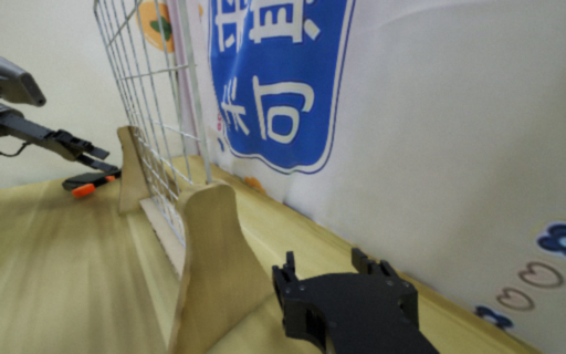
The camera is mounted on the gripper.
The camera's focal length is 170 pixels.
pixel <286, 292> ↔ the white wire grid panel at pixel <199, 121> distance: 0.127 meters
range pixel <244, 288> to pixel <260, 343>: 0.064 meters
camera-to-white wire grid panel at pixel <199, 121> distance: 0.116 meters
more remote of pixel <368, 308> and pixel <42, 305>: pixel <42, 305>
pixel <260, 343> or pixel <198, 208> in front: pixel <198, 208>
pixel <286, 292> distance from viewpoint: 0.112 meters
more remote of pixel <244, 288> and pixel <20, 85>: pixel <20, 85>
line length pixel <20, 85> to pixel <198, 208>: 0.516 meters
